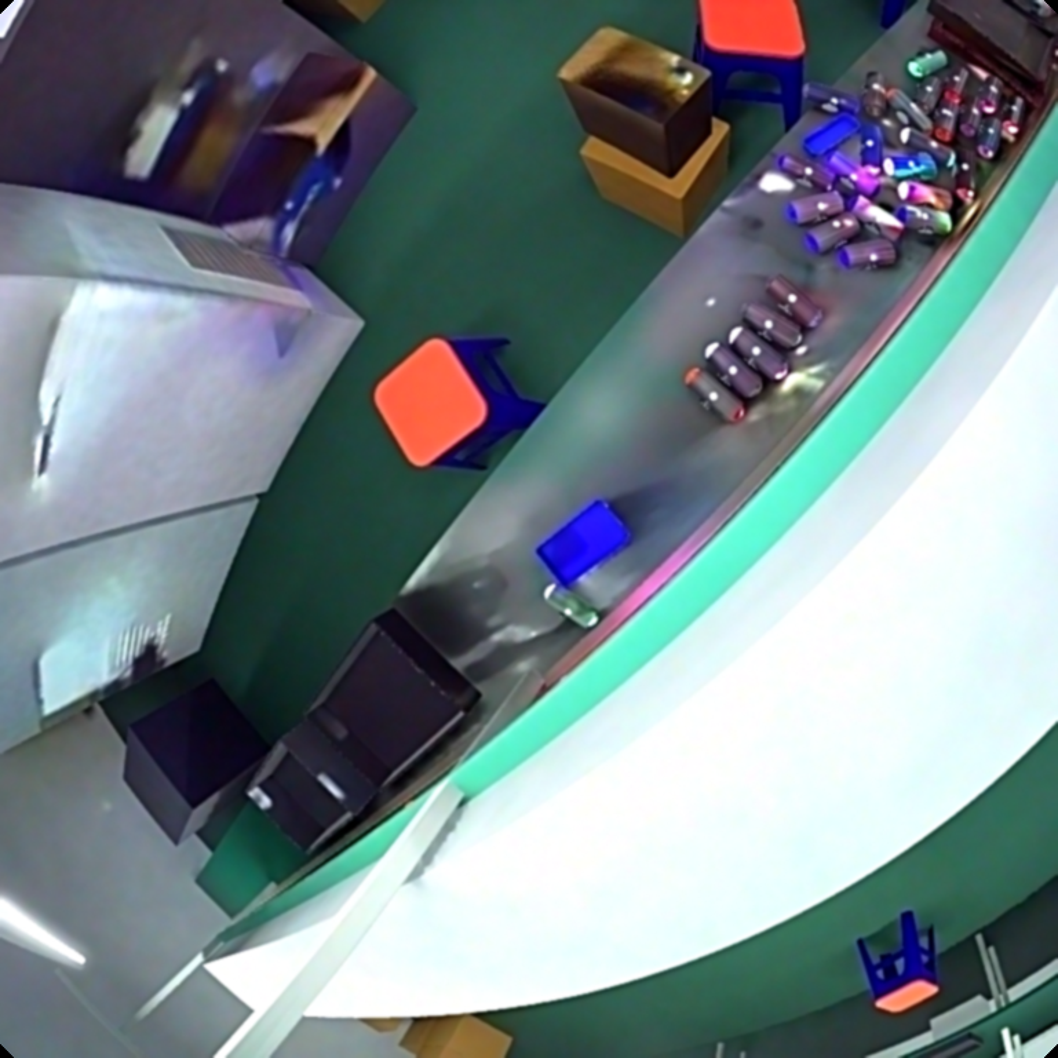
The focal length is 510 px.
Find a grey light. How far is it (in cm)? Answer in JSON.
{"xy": [923, 225], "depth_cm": 60.4}
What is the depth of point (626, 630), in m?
0.54
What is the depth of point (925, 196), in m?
0.58
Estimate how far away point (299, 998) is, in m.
0.31
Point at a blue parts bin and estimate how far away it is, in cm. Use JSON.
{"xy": [587, 539], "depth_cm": 97.1}
